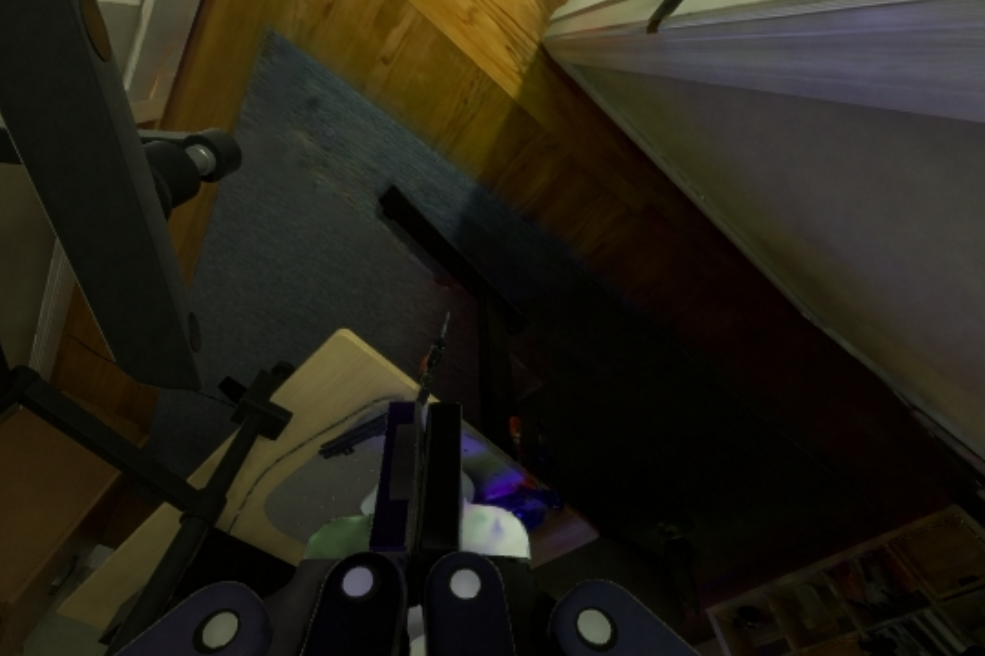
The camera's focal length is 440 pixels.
I need the approach-axis distance from the fingertips to pixel <136, 143>. Give it in inches.
Answer:
~4.5 inches.
fingertips to pixel <92, 92>, forward component along the gripper's pointing direction only, in inches?
Answer:
~3.8 inches.
In which lateral direction, left or right, does pixel <53, 83> sit relative to the gripper?
Answer:
Left.
Still short of pixel <53, 83> after the jaws advance 2 inches straight ahead? True or false?
Answer:
True.
